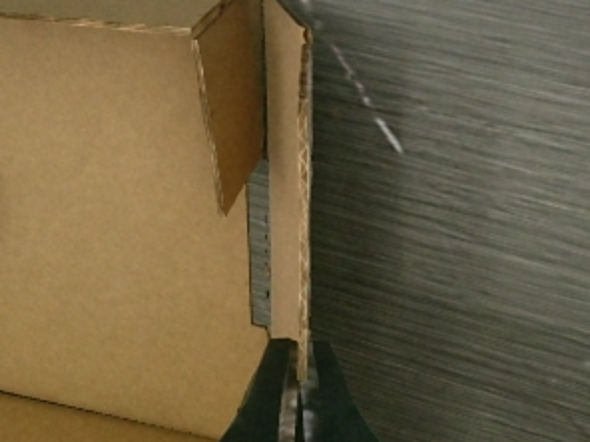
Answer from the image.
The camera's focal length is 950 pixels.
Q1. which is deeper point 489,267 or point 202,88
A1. Point 489,267 is further away.

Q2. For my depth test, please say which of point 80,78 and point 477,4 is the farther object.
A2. Point 80,78 is deeper.

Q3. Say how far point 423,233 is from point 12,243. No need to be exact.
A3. 4 inches

